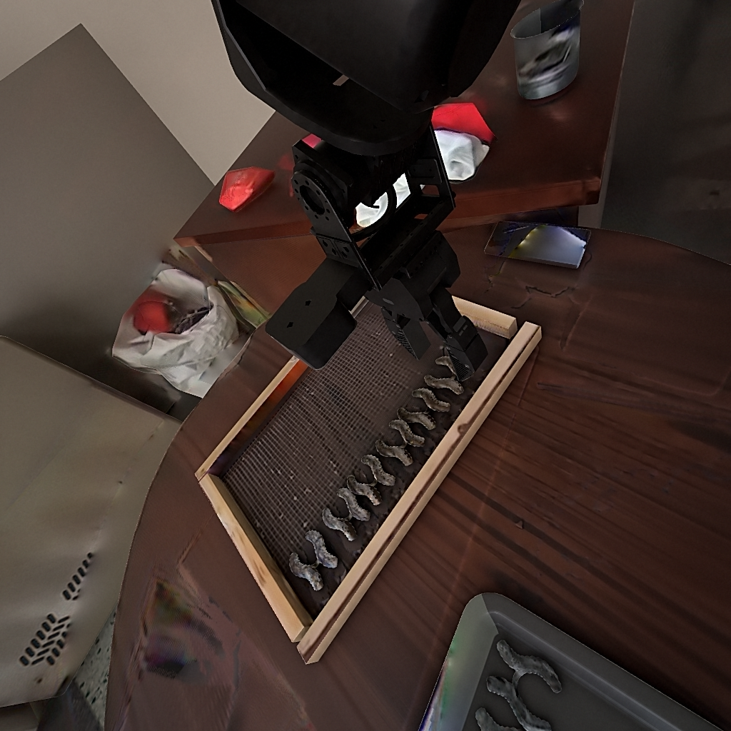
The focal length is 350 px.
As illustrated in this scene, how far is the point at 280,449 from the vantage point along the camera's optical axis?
51.1cm

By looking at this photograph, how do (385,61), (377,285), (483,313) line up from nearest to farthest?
(385,61) < (377,285) < (483,313)

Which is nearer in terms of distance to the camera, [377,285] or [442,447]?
[377,285]

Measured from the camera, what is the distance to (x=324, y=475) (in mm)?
458

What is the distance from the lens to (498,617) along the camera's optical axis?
0.991 ft

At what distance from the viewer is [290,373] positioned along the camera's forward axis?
1.821 feet

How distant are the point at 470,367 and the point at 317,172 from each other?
23.5 cm

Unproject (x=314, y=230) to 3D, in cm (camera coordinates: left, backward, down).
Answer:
(3.6, -25.0, -9.6)

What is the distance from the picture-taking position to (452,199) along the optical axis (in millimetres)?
268

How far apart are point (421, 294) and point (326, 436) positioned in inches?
10.96

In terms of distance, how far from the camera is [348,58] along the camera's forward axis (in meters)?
0.14

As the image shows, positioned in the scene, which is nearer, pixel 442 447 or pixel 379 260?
pixel 379 260

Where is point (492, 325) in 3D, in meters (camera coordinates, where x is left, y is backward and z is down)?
(-0.161, -0.446, -0.051)

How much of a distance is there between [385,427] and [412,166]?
0.30 metres

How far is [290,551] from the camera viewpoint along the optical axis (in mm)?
424

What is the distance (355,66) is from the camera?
144mm

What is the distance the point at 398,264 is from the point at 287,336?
0.10 metres
